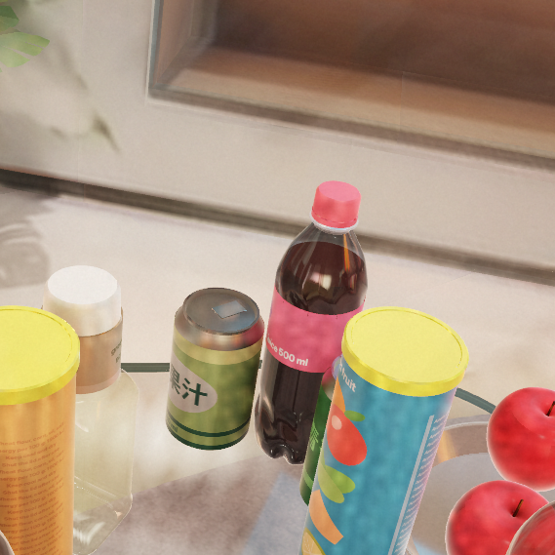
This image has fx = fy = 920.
Would you say the light green can located at x=217, y=354 is behind the blue canister located at x=390, y=462, depth-wise, from the camera's view?
A: Yes
B: No
A: Yes
Would you say the surface at x=531, y=436 or the surface at x=49, y=484 is farther from the camera?
A: the surface at x=49, y=484
B: the surface at x=531, y=436
B: the surface at x=531, y=436
Assess if the surface at x=458, y=261 is at a larger distance from the camera than the surface at x=368, y=392.
A: No
B: Yes
B: Yes
In this image, is the surface at x=356, y=356 over 200 mm away from the camera?
A: Yes
B: No
A: Yes
i need the depth for the surface at x=21, y=476
A: 83 mm
B: 149 mm
C: 477 mm
D: 267 mm
C: 477 mm
